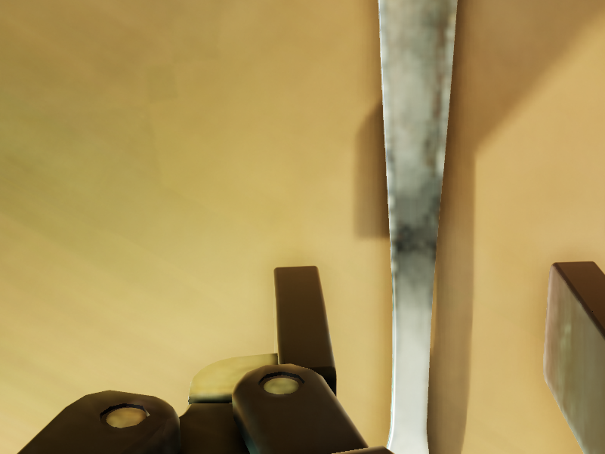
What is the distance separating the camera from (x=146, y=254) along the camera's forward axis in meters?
0.186

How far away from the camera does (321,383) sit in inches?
4.90

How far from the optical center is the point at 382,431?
7.89 inches

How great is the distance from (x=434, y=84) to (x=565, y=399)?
54mm

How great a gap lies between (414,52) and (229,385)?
0.215ft

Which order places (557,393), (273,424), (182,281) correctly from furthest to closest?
(182,281) > (557,393) > (273,424)

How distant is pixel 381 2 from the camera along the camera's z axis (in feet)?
0.548

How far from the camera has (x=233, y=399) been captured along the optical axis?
124 mm

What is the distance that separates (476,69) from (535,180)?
0.023 meters

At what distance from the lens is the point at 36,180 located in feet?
0.591

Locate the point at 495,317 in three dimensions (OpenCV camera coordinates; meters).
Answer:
(0.036, 0.017, 0.193)

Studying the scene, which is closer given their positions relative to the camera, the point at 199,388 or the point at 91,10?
the point at 199,388

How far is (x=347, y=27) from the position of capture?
17.3cm

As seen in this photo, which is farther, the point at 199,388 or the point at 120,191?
the point at 120,191

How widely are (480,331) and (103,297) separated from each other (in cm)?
7.0

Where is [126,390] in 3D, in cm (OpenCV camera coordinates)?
(-3.3, 3.1, 19.5)

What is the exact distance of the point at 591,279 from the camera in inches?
6.32

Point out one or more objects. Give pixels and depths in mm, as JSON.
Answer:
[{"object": "fork", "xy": [425, 62], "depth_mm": 169}]
